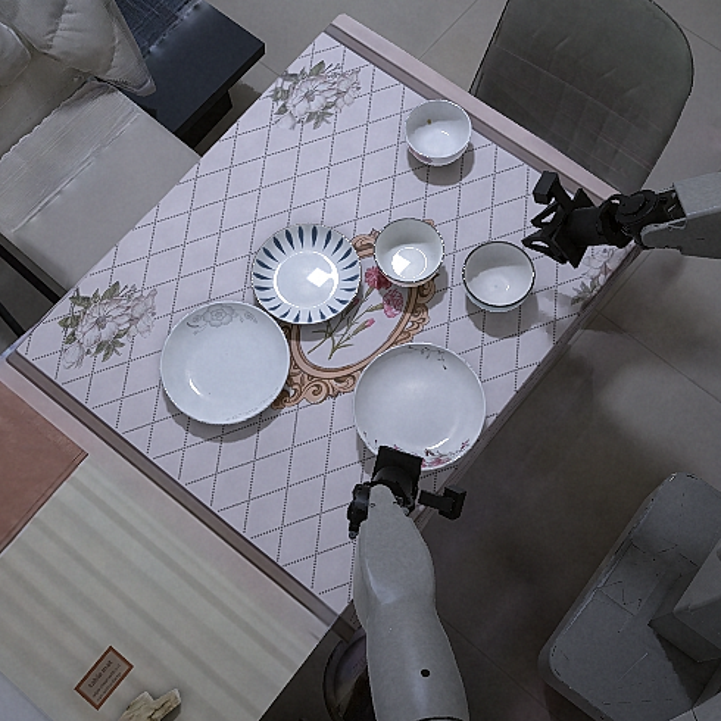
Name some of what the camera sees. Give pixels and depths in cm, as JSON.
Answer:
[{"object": "white bowl", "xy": [443, 119], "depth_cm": 181.7}, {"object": "white plate", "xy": [400, 392], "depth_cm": 164.0}]

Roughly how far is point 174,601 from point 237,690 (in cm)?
16.6

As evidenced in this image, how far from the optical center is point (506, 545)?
232.5 centimetres

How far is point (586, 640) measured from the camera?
201.3 cm

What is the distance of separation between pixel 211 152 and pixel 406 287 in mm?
434

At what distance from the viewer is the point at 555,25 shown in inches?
75.23

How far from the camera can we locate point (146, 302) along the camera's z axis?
5.725 ft

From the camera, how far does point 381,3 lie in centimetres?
281.9

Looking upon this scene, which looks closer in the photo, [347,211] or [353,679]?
[347,211]

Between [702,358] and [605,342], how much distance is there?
0.750 ft

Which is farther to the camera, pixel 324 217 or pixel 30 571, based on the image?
pixel 324 217

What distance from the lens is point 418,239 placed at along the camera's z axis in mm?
1742

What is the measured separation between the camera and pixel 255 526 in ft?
5.293

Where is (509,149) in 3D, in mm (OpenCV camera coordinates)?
(261, -369, 1810)

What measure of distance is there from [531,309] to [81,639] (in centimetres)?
87.8

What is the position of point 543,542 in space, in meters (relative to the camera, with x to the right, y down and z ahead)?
(0.411, 0.407, 2.324)

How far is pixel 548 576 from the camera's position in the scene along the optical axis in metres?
2.299

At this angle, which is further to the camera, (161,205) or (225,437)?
(161,205)
